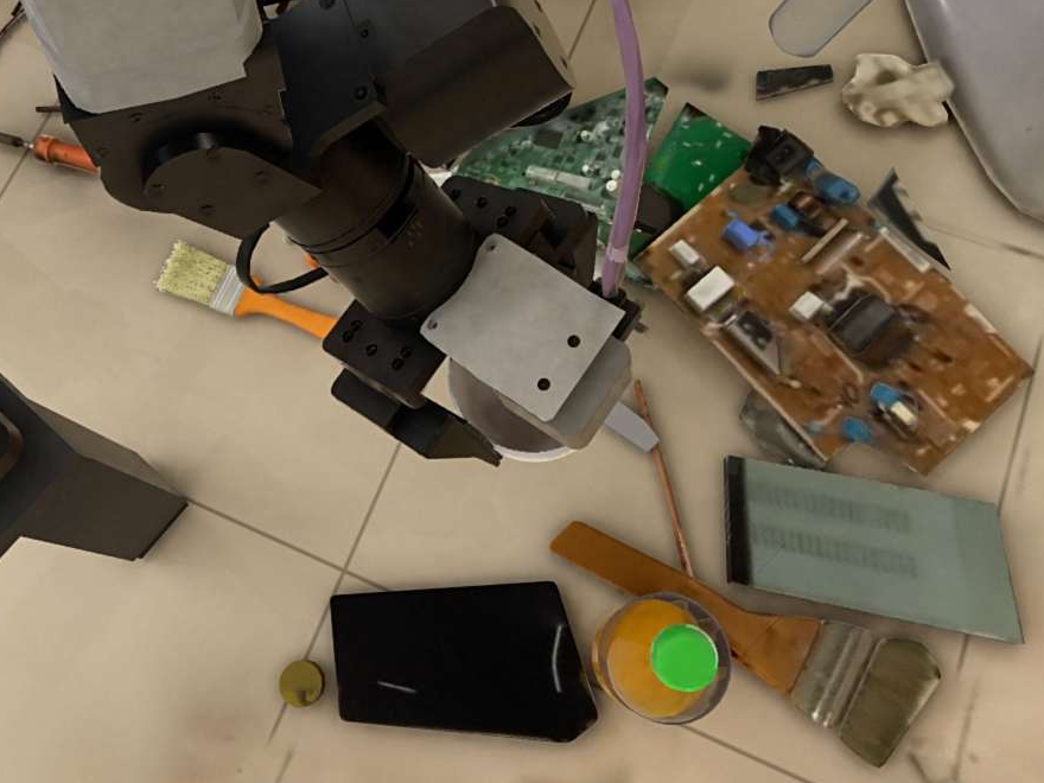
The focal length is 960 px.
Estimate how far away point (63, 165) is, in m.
0.812
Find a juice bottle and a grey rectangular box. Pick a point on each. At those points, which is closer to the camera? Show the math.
Juice bottle: at (654, 676), depth ≈ 47.0 cm
Grey rectangular box: at (821, 559), depth ≈ 63.7 cm
Compare the depths: 47.0 < 63.7
Answer: juice bottle
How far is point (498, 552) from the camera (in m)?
0.675
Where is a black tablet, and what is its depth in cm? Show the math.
Position in the image: (459, 650)
Opposite edges: (335, 676), (581, 659)
Apparent span = √((581 − 335)² + (676 − 659)²) = 247 px
True span ≈ 16.5 cm
Distance from the camera = focal length × true span / apparent span = 960 × 16.5 / 247 = 64.1 cm
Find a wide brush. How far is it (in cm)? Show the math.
Position in the image: (784, 662)
Opposite edges: (550, 543), (853, 682)
Apparent span = √((853 − 550)² + (682 − 543)²) = 333 px
True span ≈ 21.0 cm
Distance from the camera = focal length × true span / apparent span = 960 × 21.0 / 333 = 60.5 cm
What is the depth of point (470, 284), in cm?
38.5
